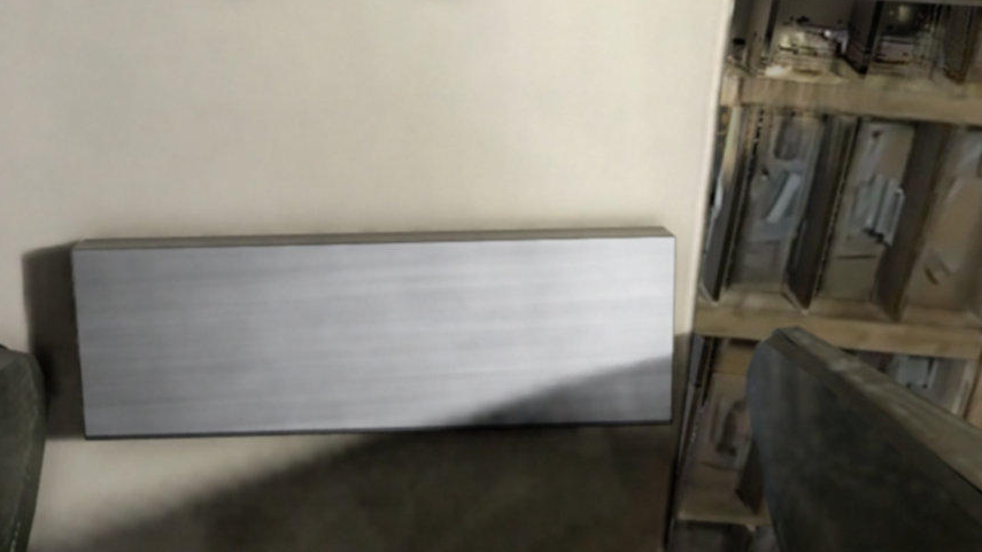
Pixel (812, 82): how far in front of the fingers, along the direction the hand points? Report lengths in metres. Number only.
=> 0.251
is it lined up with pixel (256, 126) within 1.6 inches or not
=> Yes
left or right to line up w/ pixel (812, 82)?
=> right
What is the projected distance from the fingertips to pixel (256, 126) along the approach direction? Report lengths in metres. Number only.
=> 0.022
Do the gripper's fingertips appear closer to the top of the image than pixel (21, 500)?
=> Yes
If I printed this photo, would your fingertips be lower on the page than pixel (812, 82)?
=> Yes
